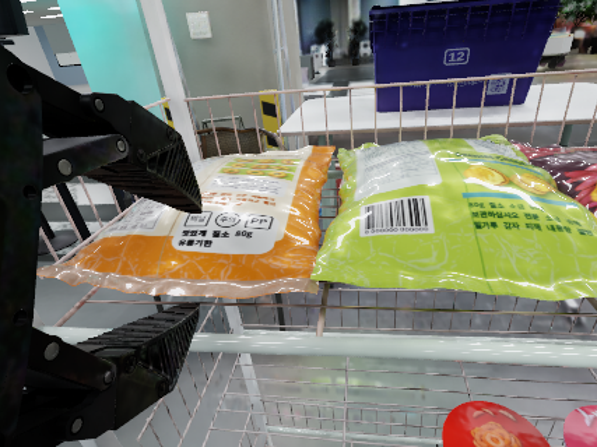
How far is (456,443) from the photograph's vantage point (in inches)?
11.92

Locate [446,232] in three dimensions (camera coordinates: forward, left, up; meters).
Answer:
(0.177, -0.080, -0.005)

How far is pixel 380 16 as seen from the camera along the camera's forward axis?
3.364 ft

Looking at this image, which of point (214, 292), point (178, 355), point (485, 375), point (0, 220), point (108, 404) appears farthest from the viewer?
point (485, 375)

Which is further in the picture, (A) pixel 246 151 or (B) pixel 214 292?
(A) pixel 246 151

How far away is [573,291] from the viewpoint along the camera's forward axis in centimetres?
14.5

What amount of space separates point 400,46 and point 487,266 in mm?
1094

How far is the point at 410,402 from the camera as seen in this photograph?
101.7cm

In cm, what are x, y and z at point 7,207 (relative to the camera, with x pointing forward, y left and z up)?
(6.7, 5.5, 0.3)

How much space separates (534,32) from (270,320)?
133.7cm

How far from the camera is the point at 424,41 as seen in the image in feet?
3.387

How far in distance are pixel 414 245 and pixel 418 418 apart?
1.019 m

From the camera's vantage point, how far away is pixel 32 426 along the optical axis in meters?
0.090

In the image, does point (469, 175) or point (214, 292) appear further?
point (469, 175)

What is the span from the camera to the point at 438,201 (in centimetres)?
19.2

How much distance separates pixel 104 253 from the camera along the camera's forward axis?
20.9 cm

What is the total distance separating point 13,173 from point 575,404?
4.436 feet

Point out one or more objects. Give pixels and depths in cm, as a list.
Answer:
- green snack bag [473, 233]: 17.4 cm
- white wire rack [509, 355]: 15.9 cm
